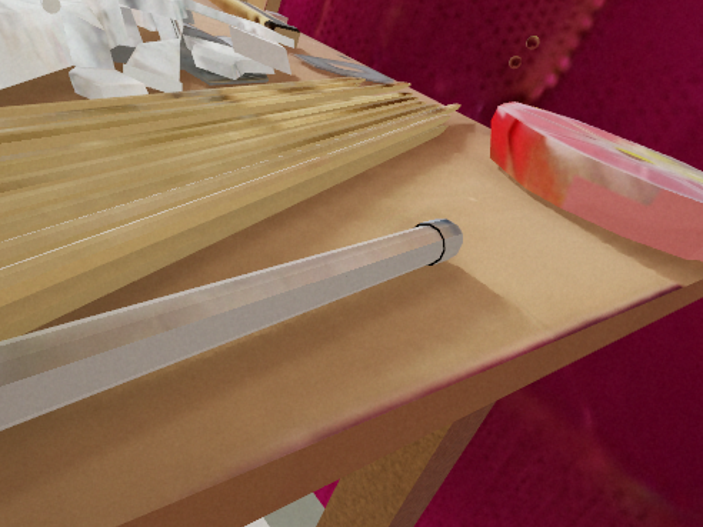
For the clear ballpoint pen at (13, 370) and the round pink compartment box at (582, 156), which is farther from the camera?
The round pink compartment box
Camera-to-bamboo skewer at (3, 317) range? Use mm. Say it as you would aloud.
Fifty-six millimetres
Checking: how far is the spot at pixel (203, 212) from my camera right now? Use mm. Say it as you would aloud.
Eighty-seven millimetres
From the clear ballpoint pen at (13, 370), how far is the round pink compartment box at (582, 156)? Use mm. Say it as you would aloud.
One hundred seventy-one millimetres
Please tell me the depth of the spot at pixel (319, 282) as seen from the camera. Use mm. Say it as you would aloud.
Seventy-eight millimetres
